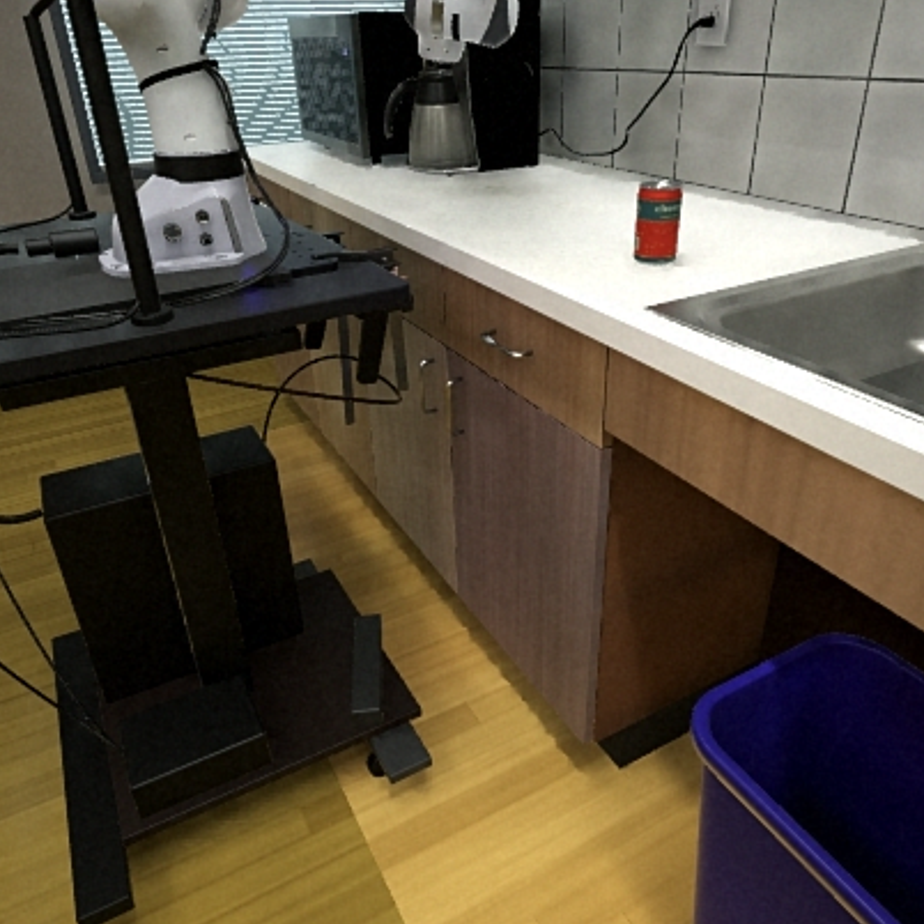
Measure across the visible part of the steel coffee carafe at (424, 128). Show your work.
Actual span ≈ 19.9 cm
Endpoints: (414, 78), (433, 169)
Apparent span = √((433 − 414)² + (169 − 78)²) = 93 px
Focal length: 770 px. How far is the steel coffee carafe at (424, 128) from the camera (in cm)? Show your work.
Distance = focal length × actual span ÷ apparent span = 770 × 19.9 ÷ 93 = 164.8 cm
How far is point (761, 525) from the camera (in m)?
0.767
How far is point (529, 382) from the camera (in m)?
1.104
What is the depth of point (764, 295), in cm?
90.3
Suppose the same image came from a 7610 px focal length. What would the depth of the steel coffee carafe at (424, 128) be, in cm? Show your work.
Distance = focal length × actual span ÷ apparent span = 7610 × 19.9 ÷ 93 = 1628.4 cm
